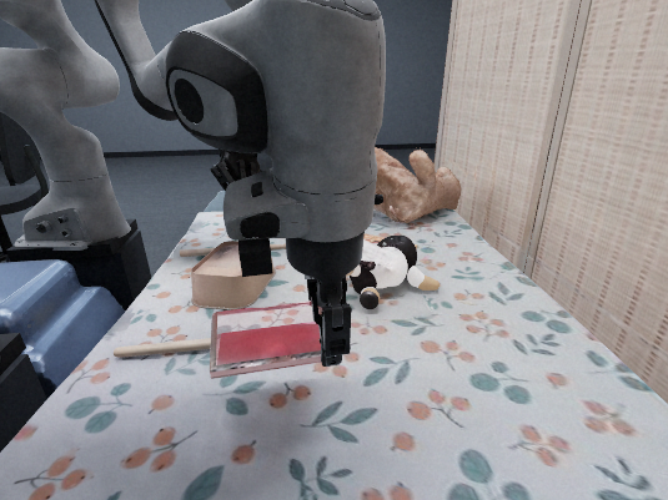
The estimated distance from the point at (448,404) to the brown plush toy seen at (411,198) is 619 millimeters.
The estimated distance from the red flat case seen at (296,329) to the wooden stick seen at (159,347) is 236 millimeters.
The estimated distance from the point at (49,112) to the point at (582,29) is 1048 millimeters.
The estimated distance from the point at (400,494) to the point at (643,296) is 587 millimeters.
The estimated distance from the point at (430,346) to the point at (375,313) is 115 millimeters.
